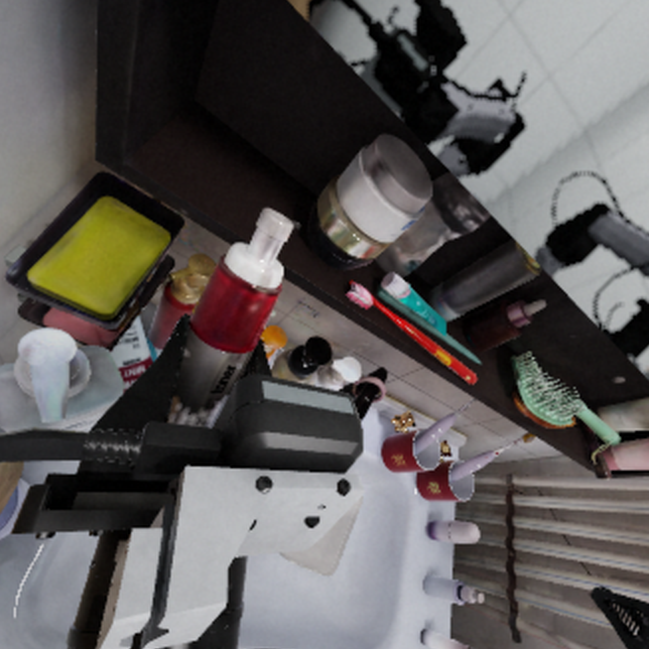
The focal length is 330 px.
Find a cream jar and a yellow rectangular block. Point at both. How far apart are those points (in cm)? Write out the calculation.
Cream jar: pixel (360, 213), depth ≈ 25.6 cm
Yellow rectangular block: pixel (120, 243), depth ≈ 30.5 cm
Offset in the image plane ≈ 22.4 cm
Depth offset = 30.5 - 25.6 = 4.9 cm
Distance = sqrt(offset in the image plane^2 + depth offset^2) = sqrt(22.4^2 + 4.9^2) = 22.9 cm
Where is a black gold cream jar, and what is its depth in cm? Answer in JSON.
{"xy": [336, 257], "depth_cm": 28.7}
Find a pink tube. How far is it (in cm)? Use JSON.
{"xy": [630, 455], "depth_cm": 49.6}
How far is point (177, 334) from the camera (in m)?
0.160
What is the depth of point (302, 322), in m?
0.557
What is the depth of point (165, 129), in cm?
25.4
